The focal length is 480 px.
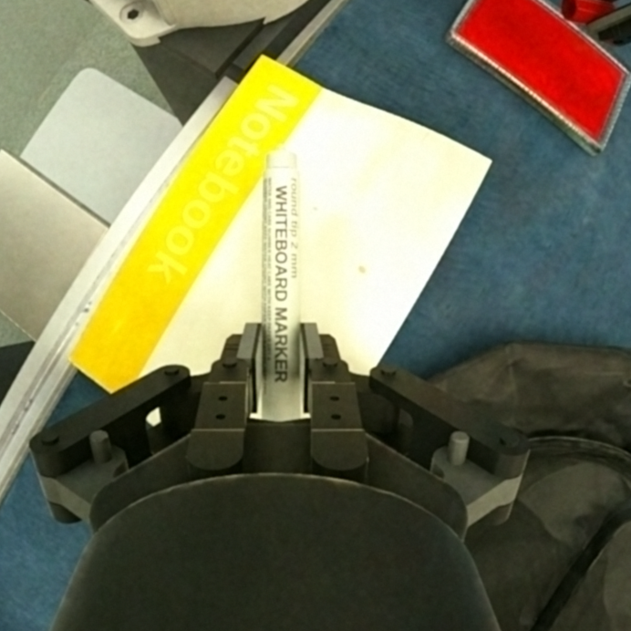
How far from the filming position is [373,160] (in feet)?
0.785

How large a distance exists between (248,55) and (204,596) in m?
0.287

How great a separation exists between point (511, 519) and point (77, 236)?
1.057 ft

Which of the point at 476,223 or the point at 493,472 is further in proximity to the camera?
the point at 476,223

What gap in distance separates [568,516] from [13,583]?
37.0 cm

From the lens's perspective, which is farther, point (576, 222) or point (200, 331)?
point (576, 222)

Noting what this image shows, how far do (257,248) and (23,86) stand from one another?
3.640 feet

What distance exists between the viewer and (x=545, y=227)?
27.5 centimetres

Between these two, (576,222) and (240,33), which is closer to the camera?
(240,33)

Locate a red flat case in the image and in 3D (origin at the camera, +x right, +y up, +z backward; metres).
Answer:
(563, 72), at (0.166, 0.156, -0.259)

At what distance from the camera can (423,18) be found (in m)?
0.263

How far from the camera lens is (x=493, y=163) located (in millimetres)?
271

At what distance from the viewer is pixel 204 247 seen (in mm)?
251

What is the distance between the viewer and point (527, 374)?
23.9 cm

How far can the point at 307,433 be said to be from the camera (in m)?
0.120

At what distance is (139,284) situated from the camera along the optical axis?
0.826 ft

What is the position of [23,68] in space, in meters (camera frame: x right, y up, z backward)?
(-0.729, 0.616, -0.934)

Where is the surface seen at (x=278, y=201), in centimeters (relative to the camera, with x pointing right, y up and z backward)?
(-1.5, 4.6, -19.0)
